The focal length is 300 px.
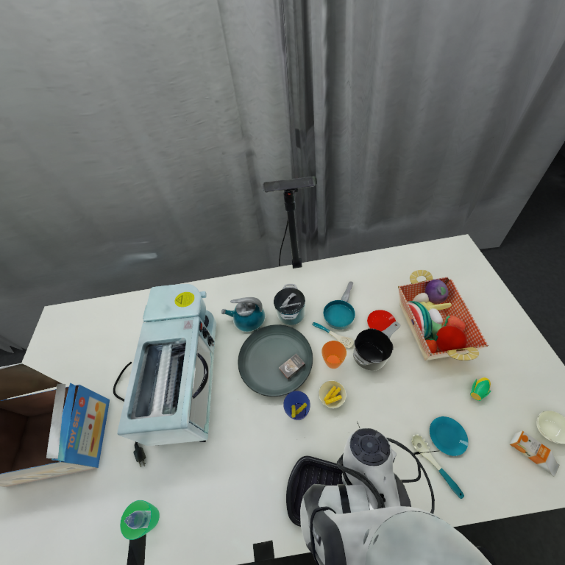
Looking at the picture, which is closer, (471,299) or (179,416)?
(179,416)

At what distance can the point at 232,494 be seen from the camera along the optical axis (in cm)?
82.3

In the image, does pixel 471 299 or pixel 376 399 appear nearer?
pixel 376 399

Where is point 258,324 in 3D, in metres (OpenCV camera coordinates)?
(-0.087, 0.151, 1.100)

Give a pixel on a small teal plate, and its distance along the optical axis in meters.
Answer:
[445,439], 0.846 meters

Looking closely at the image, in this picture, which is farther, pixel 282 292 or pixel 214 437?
pixel 282 292

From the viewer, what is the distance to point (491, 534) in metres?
1.295

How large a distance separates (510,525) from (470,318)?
1074 mm

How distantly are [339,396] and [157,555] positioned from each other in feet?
2.022

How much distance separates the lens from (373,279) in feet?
3.928

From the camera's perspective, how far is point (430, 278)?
1.052 metres

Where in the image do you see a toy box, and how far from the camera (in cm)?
[64,448], 77.9 cm

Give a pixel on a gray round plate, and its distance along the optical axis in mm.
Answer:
[268, 353], 1049 mm

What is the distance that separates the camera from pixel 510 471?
2.596ft

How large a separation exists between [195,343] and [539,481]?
97.5cm

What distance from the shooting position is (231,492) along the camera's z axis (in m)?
0.826

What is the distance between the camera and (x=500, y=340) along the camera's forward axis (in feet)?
3.279

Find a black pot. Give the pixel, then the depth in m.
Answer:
(371, 357), 1.002 m

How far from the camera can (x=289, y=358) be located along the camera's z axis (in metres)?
1.030

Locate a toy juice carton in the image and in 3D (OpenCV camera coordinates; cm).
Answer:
(536, 448), at (65.6, 42.8, 78.0)

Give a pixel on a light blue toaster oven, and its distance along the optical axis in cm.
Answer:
(171,314), 94.3 cm

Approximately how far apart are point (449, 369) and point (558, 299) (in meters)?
1.546

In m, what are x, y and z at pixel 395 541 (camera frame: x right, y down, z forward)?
(0.097, 0.223, 0.260)
